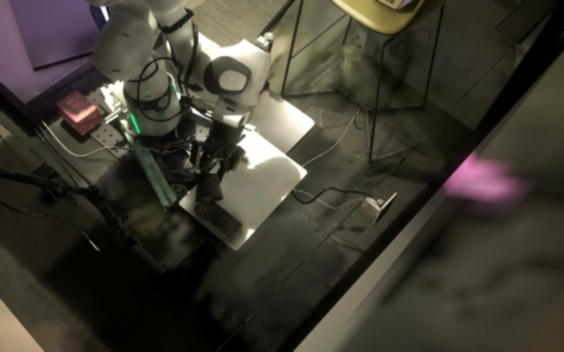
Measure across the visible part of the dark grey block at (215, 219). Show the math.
Actual span ≈ 5.7 cm
Opposite edges: (210, 227), (224, 210)
Apparent span = √((224 − 210)² + (227 − 210)²) = 22 px
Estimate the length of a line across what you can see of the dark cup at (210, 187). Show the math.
Actual span ≈ 5.8 cm
Opposite edges: (196, 187), (221, 187)
Apparent span = 221 − 196 = 25 px
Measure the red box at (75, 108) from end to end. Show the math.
Actual span ≈ 11.0 cm
Opposite edges: (64, 97), (93, 126)
Apparent span = √((93 − 64)² + (126 − 97)²) = 41 px
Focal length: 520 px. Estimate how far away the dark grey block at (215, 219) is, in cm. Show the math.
Distance from the camera = focal length × actual span / apparent span = 520 × 5.7 / 22 = 134.7 cm
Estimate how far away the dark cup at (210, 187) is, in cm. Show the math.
Distance from the camera = focal length × actual span / apparent span = 520 × 5.8 / 25 = 120.6 cm
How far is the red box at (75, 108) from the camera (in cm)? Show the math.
Distance from the camera = focal length × actual span / apparent span = 520 × 11.0 / 41 = 139.5 cm
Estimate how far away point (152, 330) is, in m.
1.983
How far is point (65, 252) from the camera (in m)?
2.111
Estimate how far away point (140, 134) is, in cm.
143.6
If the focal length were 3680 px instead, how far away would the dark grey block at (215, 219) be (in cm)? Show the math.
Distance from the camera = focal length × actual span / apparent span = 3680 × 5.7 / 22 = 953.5 cm
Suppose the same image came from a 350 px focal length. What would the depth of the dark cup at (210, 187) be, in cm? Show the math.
Distance from the camera = focal length × actual span / apparent span = 350 × 5.8 / 25 = 81.2 cm
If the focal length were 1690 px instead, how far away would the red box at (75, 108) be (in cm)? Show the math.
Distance from the camera = focal length × actual span / apparent span = 1690 × 11.0 / 41 = 453.4 cm
